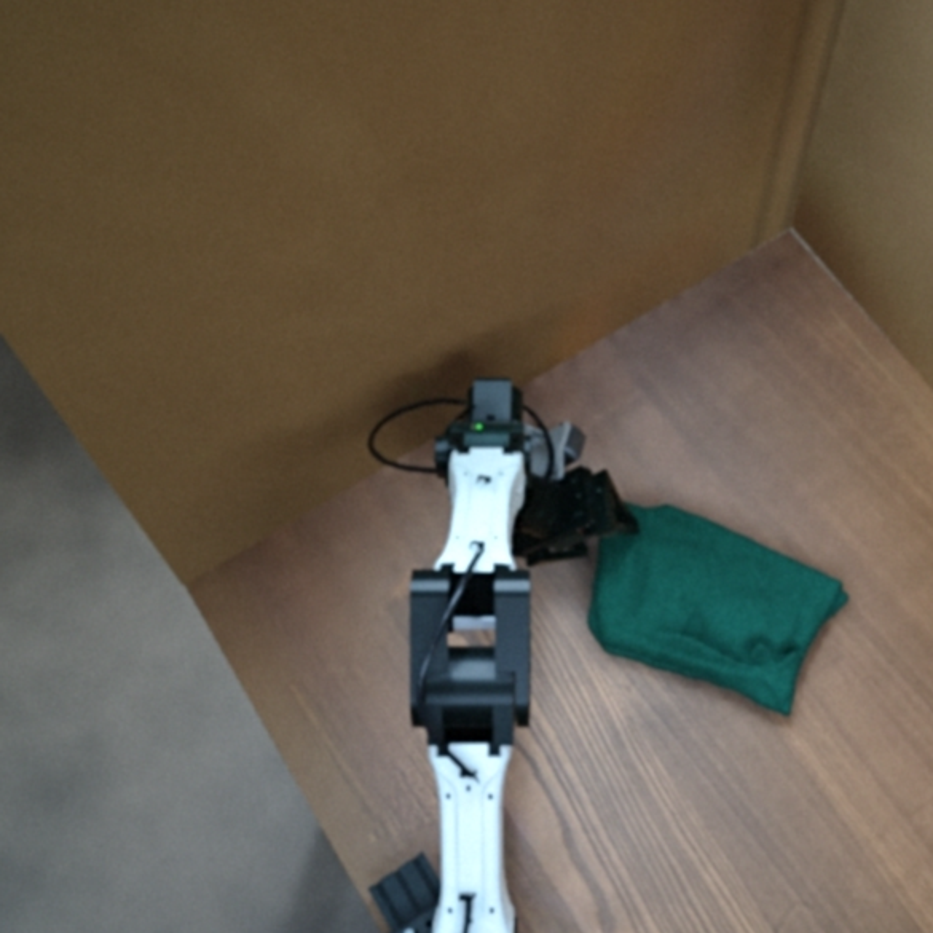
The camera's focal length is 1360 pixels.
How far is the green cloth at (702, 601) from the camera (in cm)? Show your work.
Real size: about 23.4 cm
Edges: (596, 564), (813, 640)
Apparent size = sqrt((813 - 596)^2 + (640 - 564)^2) = 230 px
Depth = focal length * real size / apparent size = 1360 * 23.4 / 230 = 138.4 cm
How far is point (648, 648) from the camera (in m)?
1.366
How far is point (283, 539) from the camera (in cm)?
145.0
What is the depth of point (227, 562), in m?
1.436
